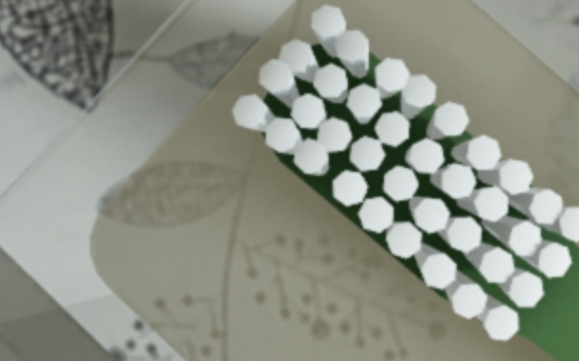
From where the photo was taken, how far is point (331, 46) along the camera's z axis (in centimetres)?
9.9

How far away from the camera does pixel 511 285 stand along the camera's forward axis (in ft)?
0.294

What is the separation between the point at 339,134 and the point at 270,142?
0.013 meters

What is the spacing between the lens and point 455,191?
9.1 centimetres

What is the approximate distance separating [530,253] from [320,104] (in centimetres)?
4.6

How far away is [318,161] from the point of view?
93 mm

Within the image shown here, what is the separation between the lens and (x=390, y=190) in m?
0.092

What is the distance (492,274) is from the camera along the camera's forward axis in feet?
0.296

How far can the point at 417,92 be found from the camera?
0.091 meters

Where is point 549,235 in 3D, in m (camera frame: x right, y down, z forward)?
(0.054, 0.012, 0.103)

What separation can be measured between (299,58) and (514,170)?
4.4cm

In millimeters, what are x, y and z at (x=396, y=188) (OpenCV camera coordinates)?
(19, 1, 91)

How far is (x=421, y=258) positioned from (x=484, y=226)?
0.018 m

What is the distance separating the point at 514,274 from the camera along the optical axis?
0.299ft
